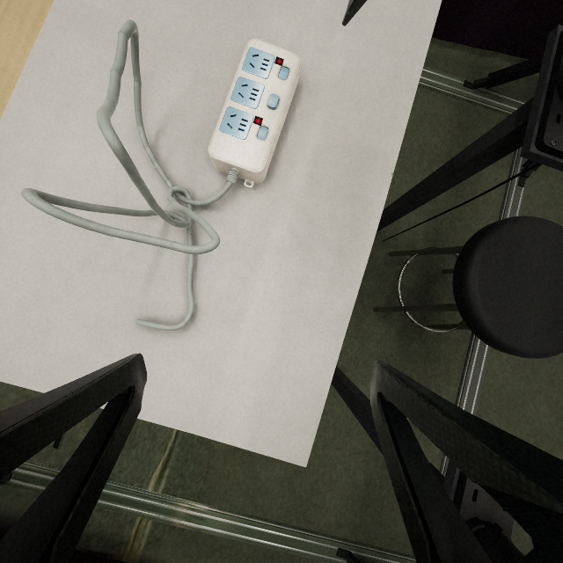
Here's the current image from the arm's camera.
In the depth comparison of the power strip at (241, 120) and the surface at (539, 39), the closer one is the power strip at (241, 120).
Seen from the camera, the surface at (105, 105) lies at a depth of fifteen centimetres.
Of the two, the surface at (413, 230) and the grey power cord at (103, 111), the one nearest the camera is the grey power cord at (103, 111).
